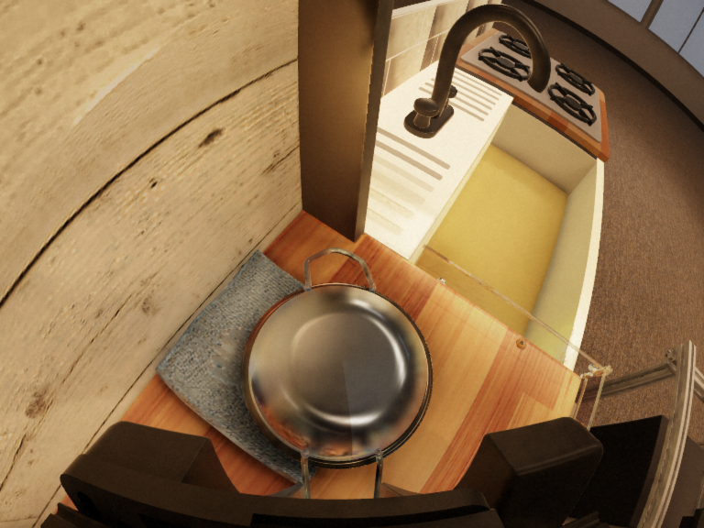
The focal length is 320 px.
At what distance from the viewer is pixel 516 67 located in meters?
0.403

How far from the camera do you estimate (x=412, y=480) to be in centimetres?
15.0

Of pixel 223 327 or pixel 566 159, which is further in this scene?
pixel 566 159

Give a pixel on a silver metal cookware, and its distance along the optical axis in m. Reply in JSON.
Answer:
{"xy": [330, 408], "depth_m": 0.119}

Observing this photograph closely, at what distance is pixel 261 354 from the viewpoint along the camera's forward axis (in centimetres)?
13.4

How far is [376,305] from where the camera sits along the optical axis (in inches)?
5.75

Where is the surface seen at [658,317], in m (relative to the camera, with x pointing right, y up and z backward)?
(1.181, -0.207, -0.826)

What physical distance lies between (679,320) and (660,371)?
1142 mm

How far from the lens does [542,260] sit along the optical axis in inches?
13.80

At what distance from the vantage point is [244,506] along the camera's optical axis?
29 millimetres

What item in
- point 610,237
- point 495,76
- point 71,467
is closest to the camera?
point 71,467

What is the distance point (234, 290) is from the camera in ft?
0.608

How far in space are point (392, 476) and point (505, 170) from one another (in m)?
0.411

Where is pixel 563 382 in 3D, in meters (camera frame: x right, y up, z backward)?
(0.149, -0.084, -0.183)

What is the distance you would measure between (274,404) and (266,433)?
0.027m

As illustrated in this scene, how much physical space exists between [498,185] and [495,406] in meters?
0.316

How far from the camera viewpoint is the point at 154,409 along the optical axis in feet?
0.501

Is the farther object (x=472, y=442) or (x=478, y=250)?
(x=478, y=250)
